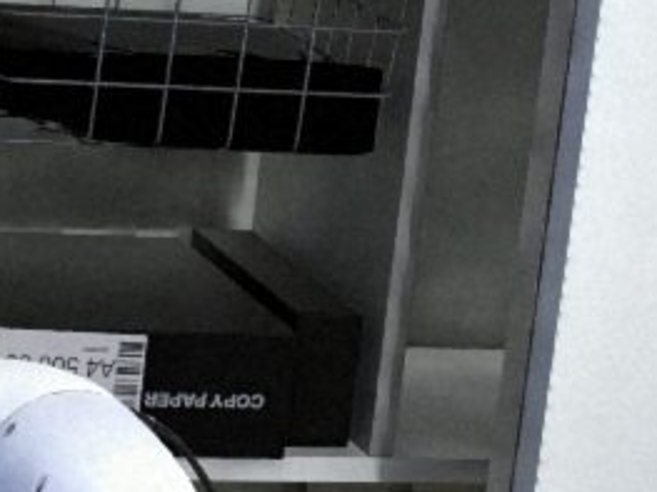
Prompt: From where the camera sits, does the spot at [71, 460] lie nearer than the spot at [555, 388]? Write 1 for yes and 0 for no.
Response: 1

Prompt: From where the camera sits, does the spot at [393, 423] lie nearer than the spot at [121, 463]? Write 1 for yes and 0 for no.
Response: 0

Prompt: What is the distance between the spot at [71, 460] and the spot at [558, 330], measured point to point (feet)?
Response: 1.6

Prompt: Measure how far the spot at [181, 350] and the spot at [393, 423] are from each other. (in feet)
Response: 0.6

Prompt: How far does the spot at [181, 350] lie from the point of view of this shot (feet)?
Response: 8.3

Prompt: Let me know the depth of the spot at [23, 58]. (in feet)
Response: 8.2

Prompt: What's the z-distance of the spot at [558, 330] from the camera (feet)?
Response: 7.5

